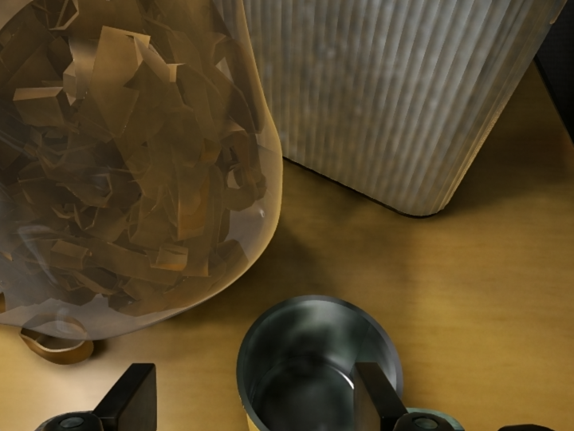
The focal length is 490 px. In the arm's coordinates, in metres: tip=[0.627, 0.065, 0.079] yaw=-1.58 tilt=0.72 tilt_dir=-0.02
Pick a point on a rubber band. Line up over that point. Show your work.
Rubber band: at (84, 351)
Spot straight below the gripper: (255, 415)
Error right in the picture ≈ -0.086 m
Error up in the picture ≈ 0.046 m
Picture right, in the arm's axes = (cos(yaw), sin(yaw)) = (cos(-1.58), sin(-1.58)) = (-0.009, -1.000)
Picture up, in the arm's axes = (-sin(yaw), cos(yaw)) = (1.000, -0.009)
Move = error right × picture right + error up × picture up = -0.086 × (-0.009, -1.000) + 0.046 × (1.000, -0.009) = (0.047, 0.086) m
Goal = tip + move = (0.627, 0.065) + (0.047, 0.086) = (0.674, 0.151) m
Distance to move = √(0.047² + 0.086²) = 0.098 m
Lined up already (within 0.02 m)? 0.098 ≥ 0.02, so no
